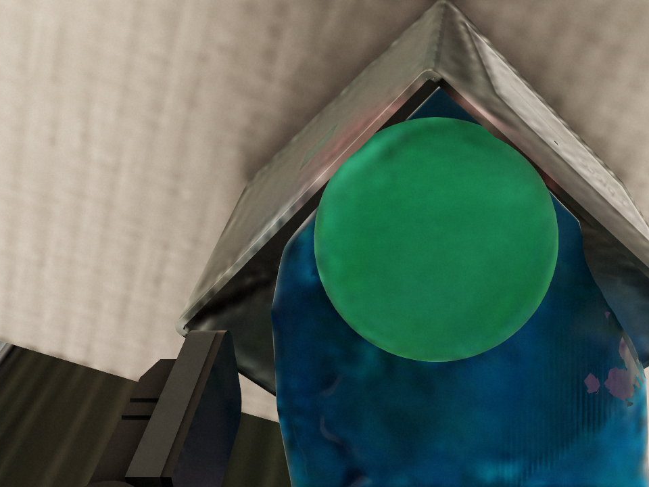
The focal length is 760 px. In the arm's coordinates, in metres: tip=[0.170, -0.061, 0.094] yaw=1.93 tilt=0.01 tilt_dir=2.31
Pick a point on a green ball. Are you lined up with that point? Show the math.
Green ball: at (426, 287)
Going straight down, the gripper lands at: (443, 295)
Error right in the image ≈ -0.003 m
Error up in the image ≈ 0.002 m
Image right, in the arm's axes = (cos(yaw), sin(yaw)) = (cos(1.93), sin(1.93)) = (-0.352, 0.936)
Image up, in the arm's axes = (-sin(yaw), cos(yaw)) = (-0.936, -0.352)
Move = error right · image right + error up · image up = -0.003 · (-0.352, 0.936) + 0.002 · (-0.936, -0.352) = (-0.001, -0.004) m
New position = tip + move = (0.170, -0.061) + (-0.001, -0.004) = (0.169, -0.065) m
Length of the move = √((-0.001)² + (-0.004)²) = 0.004 m
Lined up (within 0.02 m)? 0.004 < 0.02, so yes
